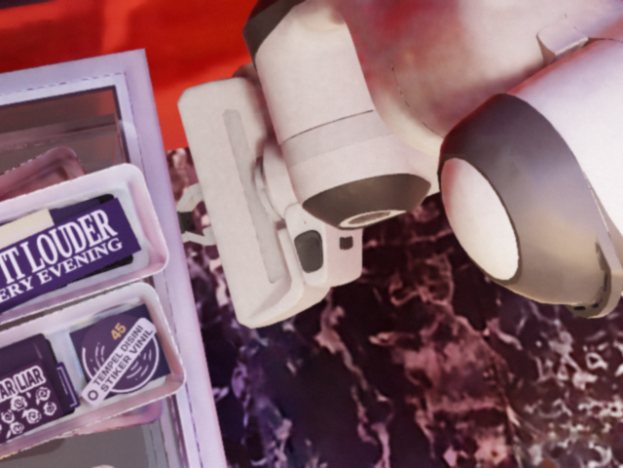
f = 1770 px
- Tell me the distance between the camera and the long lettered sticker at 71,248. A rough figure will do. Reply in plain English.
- It's roughly 1.3 m from the lens.
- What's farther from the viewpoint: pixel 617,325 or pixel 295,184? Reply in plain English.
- Pixel 617,325 is more distant.
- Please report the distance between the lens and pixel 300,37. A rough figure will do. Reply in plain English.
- Somewhere near 1.2 m.
